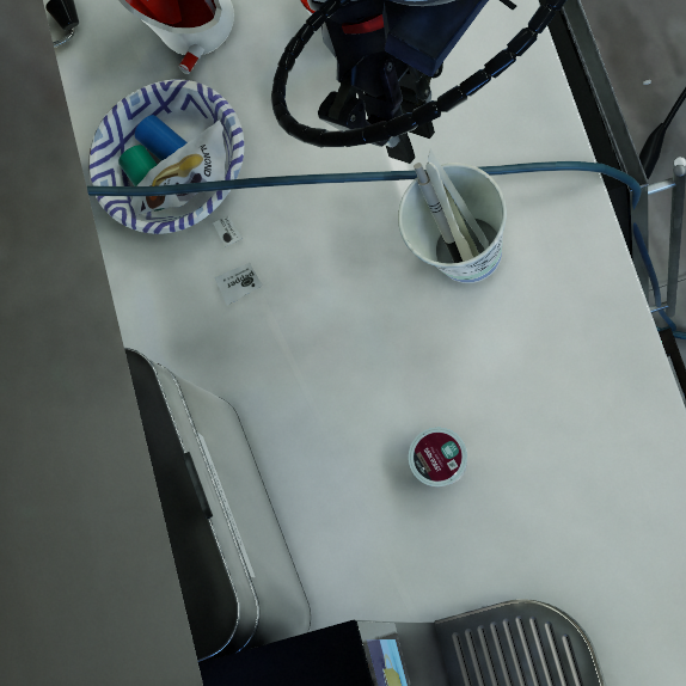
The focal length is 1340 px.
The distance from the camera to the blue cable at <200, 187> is 1.115 metres.
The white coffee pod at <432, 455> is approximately 0.049 metres in width.
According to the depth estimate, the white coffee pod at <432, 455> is 1.121 metres from the camera.
